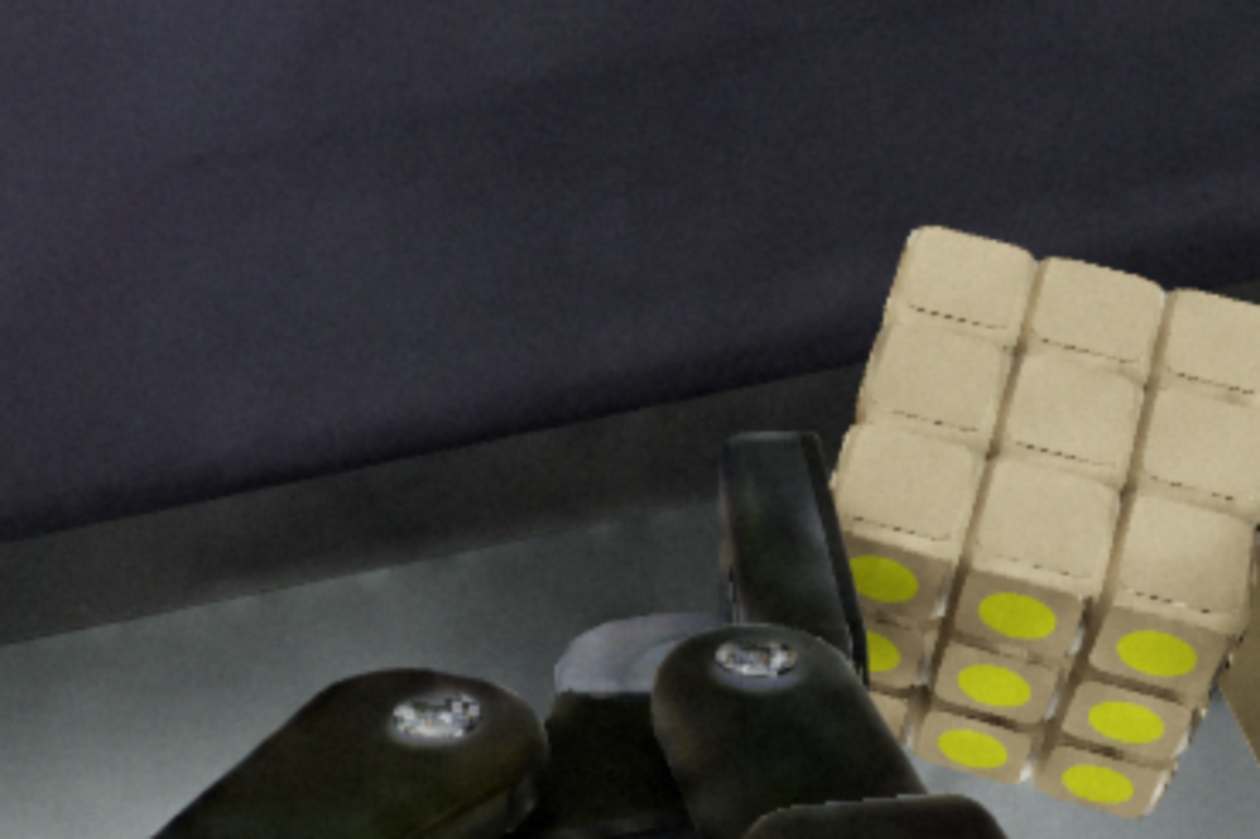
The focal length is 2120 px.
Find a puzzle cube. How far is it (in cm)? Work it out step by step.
Location: (1083, 662)
Opposite edges: (983, 777), (1110, 271)
Size in the image = √((1110 − 983)² + (777 − 271)²) = 522 px
Actual size ≈ 4.1 cm
Depth = focal length × actual size ÷ size in the image = 2120 × 4.1 ÷ 522 = 16.7 cm
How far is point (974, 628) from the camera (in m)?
0.155
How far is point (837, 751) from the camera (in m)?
0.112
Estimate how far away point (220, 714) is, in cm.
31.7
